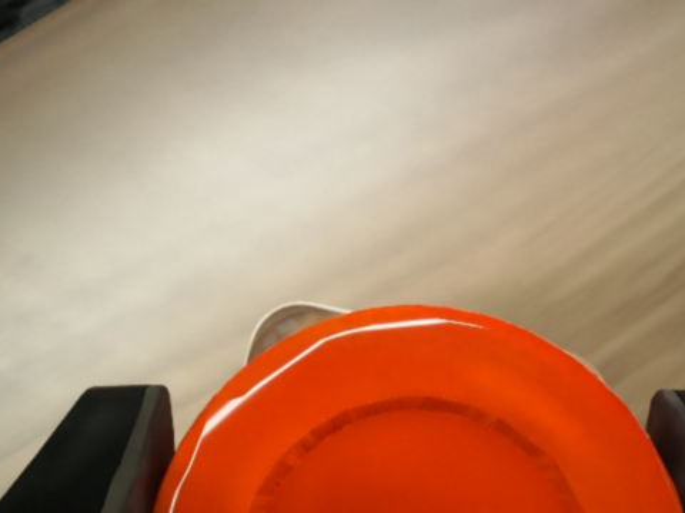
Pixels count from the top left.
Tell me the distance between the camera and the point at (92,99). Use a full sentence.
In this image, the depth of the point at (92,99) is roughly 203 millimetres.

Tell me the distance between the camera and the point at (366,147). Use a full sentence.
In this image, the depth of the point at (366,147) is roughly 201 millimetres.

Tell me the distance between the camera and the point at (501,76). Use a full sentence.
In this image, the depth of the point at (501,76) is roughly 204 millimetres.

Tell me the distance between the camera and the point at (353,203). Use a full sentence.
In this image, the depth of the point at (353,203) is roughly 199 millimetres.

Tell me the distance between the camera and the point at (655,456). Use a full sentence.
In this image, the depth of the point at (655,456) is roughly 59 millimetres.

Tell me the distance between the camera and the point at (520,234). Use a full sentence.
In this image, the depth of the point at (520,234) is roughly 198 millimetres.

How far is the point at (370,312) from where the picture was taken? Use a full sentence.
Looking through the camera, the point at (370,312) is about 61 millimetres away.

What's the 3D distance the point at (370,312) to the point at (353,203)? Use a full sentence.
Going straight from the point at (370,312) to the point at (353,203) covers 139 millimetres.

